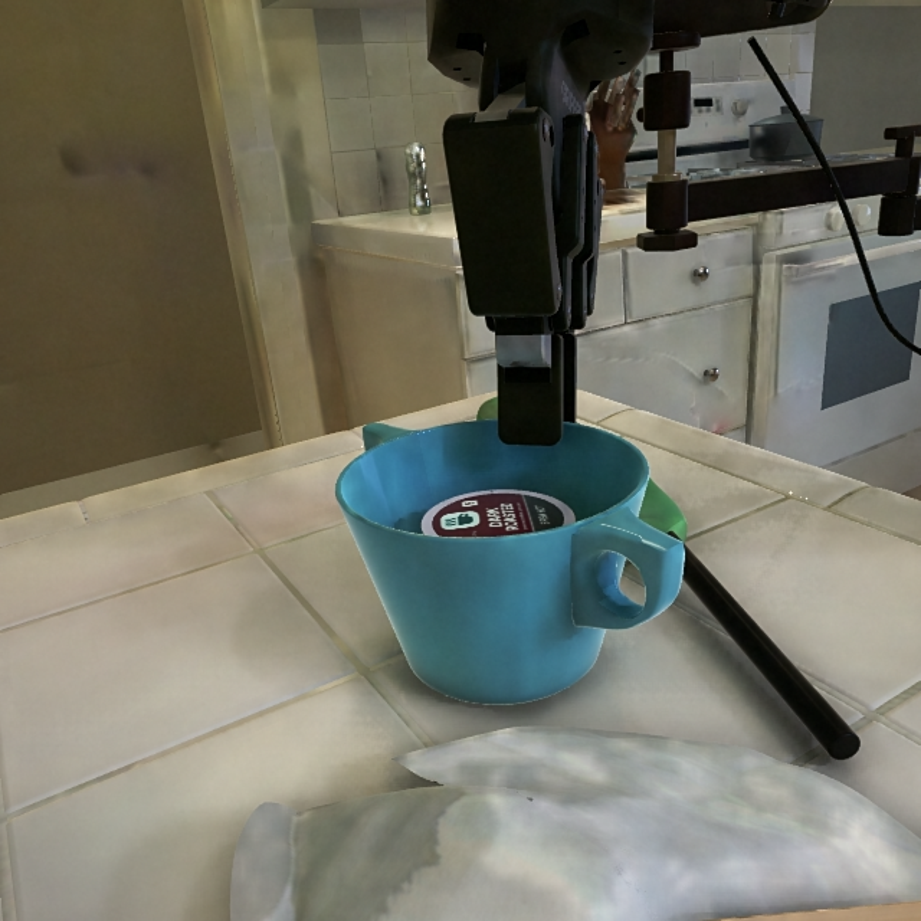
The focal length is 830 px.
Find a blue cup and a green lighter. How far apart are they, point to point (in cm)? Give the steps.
Blue cup: at (533, 645), depth ≈ 23.9 cm
Green lighter: at (769, 665), depth ≈ 24.6 cm
Offset in the image plane ≈ 7.1 cm
Depth offset = 24.6 − 23.9 = 0.7 cm
Straight-line distance = √(offset in the image plane² + depth offset²) = √(7.1² + 0.7²) = 7.1 cm
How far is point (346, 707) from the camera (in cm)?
26.1
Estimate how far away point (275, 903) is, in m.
0.166
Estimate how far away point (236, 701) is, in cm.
26.8
